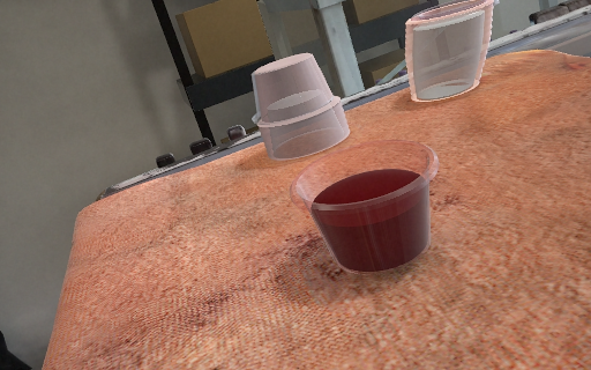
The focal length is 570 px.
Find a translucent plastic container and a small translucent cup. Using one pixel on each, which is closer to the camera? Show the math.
Translucent plastic container: pixel (435, 12), depth: about 32.9 cm
Small translucent cup: pixel (271, 93), depth: about 28.5 cm
Depths: 28.5 < 32.9
Closer to the camera: small translucent cup
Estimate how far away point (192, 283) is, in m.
0.194
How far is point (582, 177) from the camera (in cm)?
18.3
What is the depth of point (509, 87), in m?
0.295
